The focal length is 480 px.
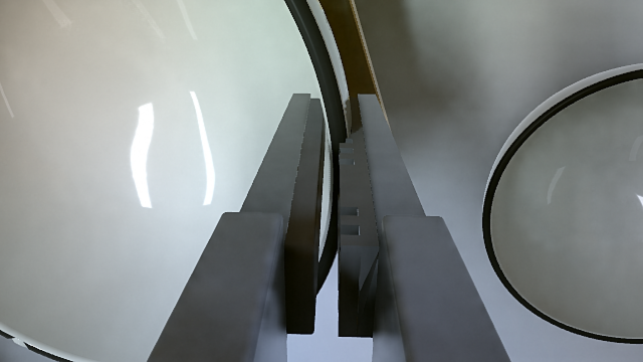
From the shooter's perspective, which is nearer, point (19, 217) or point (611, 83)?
point (19, 217)

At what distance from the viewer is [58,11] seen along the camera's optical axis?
125 mm

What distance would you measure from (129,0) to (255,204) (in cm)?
9.4

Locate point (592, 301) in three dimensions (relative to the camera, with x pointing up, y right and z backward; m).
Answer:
(-0.053, 0.120, -0.213)

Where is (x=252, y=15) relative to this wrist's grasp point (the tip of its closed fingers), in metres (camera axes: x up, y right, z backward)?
(0.027, -0.019, -0.015)

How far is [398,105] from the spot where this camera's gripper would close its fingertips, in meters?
0.15

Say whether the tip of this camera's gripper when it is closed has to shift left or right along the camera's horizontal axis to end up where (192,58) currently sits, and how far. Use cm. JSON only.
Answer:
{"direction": "left", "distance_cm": 3.8}

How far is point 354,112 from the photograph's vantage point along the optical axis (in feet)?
0.29

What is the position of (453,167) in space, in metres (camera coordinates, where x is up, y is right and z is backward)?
(0.007, 0.068, -0.249)

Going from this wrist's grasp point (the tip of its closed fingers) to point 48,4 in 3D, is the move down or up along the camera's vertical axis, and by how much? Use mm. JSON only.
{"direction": "up", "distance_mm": 34}

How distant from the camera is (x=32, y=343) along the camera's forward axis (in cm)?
11.6

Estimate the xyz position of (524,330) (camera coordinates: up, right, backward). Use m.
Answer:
(-0.087, 0.118, -0.280)

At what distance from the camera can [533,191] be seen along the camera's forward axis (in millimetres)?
226

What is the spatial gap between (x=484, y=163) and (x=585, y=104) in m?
0.06

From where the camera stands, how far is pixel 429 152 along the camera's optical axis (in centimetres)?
24.9

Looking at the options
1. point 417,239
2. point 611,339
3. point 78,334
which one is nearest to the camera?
point 417,239

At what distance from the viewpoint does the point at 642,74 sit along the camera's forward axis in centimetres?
15.5

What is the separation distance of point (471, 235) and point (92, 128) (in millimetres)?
198

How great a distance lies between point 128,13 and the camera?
4.97 inches

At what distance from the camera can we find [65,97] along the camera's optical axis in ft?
0.45

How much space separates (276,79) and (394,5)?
126 mm

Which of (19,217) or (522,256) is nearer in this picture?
(19,217)

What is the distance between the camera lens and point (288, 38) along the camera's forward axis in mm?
109

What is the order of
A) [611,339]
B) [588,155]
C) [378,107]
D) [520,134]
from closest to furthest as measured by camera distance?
[378,107] < [520,134] < [611,339] < [588,155]

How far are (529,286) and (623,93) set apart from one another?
89mm

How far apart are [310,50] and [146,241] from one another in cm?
9.4

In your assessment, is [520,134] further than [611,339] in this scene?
No
